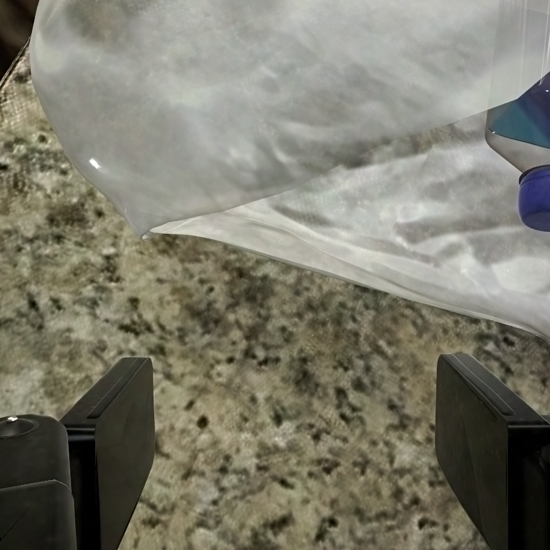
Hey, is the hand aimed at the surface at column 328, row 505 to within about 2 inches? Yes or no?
no
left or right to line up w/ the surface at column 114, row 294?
left
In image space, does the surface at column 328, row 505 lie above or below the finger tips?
below
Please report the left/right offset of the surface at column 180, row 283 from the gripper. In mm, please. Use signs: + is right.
-54
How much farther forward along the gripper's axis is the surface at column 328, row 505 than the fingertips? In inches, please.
5.8
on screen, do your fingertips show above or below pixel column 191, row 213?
below
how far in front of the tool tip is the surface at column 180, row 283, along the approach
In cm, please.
17.0
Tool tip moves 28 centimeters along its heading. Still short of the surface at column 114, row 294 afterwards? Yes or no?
no
